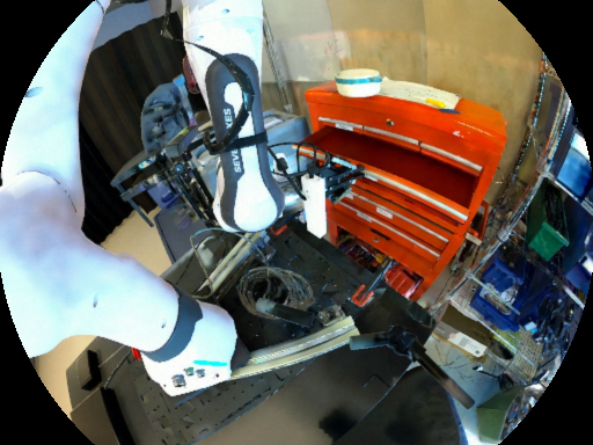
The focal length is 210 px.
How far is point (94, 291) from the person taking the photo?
10.0 centimetres

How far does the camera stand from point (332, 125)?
0.655 meters

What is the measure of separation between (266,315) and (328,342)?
0.431 ft

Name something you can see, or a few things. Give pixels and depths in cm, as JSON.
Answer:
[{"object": "coiled cable", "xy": [266, 275], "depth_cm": 43.3}, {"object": "green bin", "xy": [528, 236], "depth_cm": 29.8}, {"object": "blue bin", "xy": [490, 315], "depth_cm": 49.1}]

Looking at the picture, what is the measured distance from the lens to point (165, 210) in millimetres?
1285

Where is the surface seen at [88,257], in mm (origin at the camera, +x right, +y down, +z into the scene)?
(-161, 27, 100)

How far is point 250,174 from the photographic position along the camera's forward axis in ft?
0.824

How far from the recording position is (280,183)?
40.8cm

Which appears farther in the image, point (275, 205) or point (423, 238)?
point (423, 238)

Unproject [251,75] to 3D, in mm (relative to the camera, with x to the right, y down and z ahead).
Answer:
(-49, -161, 184)

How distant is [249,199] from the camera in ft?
0.876

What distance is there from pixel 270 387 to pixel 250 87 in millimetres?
436

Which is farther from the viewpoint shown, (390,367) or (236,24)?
(390,367)

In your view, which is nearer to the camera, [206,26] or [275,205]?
[206,26]

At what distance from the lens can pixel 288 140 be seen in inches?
31.76

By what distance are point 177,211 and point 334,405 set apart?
1356 mm

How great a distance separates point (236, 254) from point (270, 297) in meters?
0.132

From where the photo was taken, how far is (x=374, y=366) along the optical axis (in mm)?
286
